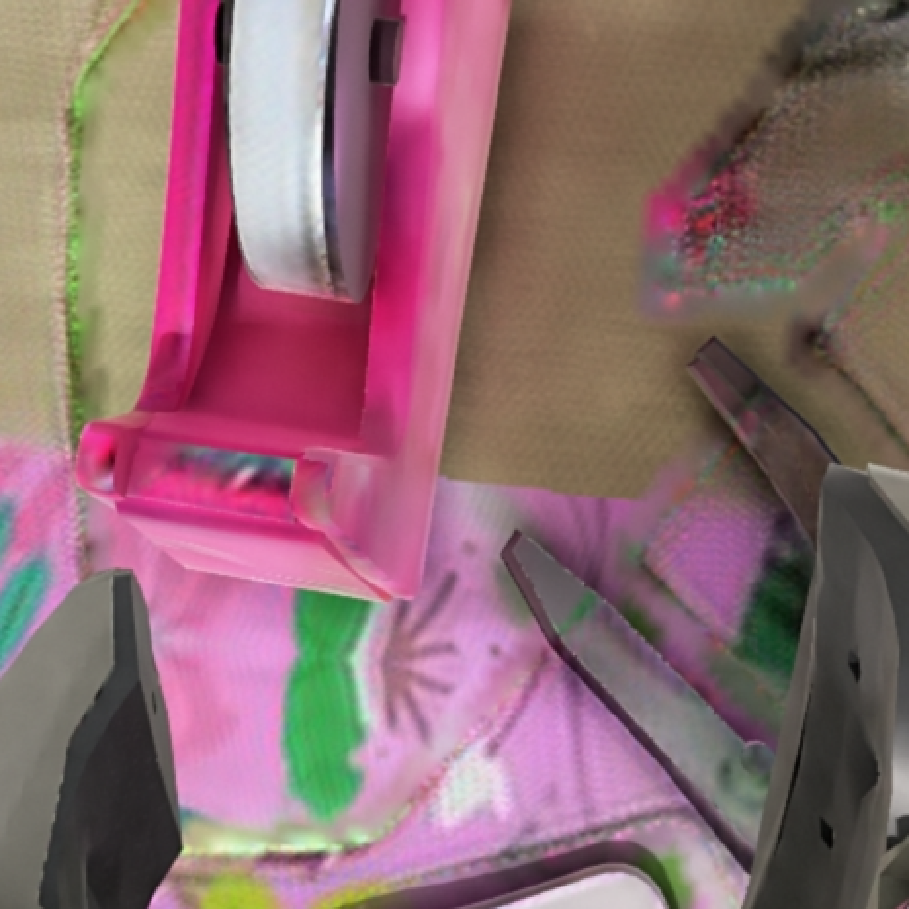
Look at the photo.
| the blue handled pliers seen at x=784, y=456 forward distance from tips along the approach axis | 13.8 cm. |
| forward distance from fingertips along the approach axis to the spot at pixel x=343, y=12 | 10.8 cm. |
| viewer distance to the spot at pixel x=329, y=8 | 19.9 cm. |
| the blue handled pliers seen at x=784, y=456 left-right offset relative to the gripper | 6.2 cm right. |
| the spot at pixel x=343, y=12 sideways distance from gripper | 1.9 cm left. |
